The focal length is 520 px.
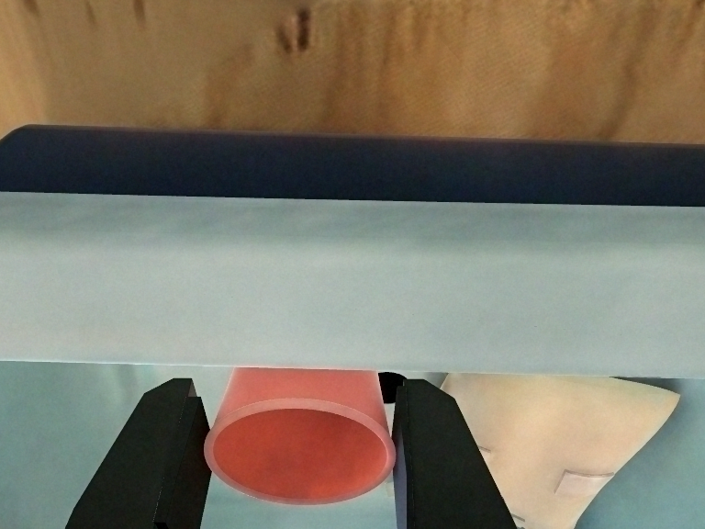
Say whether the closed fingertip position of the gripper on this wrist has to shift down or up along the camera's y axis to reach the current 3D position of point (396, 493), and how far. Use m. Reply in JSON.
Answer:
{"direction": "down", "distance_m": 0.018}

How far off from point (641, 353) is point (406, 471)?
4.8 centimetres

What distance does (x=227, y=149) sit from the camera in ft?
0.404

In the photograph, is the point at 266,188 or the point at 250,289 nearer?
the point at 250,289

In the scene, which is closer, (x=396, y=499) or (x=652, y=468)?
(x=396, y=499)

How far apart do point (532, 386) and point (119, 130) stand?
136mm

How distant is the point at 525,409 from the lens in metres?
0.157

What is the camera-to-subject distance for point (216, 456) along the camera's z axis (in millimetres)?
120

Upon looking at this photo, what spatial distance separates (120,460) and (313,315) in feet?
0.193

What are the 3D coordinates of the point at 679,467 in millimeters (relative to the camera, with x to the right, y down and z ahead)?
(109, 68, 175)

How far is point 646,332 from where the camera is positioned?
0.254 ft

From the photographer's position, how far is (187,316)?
0.244ft

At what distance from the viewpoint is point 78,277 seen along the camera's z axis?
0.070 m

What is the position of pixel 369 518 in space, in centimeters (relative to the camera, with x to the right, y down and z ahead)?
(0.7, 11.1, 22.6)

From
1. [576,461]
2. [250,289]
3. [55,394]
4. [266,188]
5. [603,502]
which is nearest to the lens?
[250,289]

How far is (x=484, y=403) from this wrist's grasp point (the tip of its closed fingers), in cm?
5.9

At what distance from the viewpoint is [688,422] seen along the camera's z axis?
0.170 metres

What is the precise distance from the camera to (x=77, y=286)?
71 millimetres

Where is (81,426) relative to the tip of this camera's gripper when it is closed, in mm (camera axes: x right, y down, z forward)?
(-70, 14, 29)

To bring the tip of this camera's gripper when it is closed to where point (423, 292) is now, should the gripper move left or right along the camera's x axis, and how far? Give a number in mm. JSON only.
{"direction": "right", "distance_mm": 22}

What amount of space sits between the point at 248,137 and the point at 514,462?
13.5 cm

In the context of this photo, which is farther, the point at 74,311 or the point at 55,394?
the point at 55,394

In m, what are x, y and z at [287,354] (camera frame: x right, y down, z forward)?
(-0.010, 0.014, 0.080)

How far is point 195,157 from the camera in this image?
11.9 centimetres

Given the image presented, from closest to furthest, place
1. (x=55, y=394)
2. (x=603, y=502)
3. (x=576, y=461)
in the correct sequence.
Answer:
(x=55, y=394) < (x=576, y=461) < (x=603, y=502)

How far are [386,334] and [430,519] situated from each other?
0.135 ft

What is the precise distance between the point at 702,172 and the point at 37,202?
0.450 ft
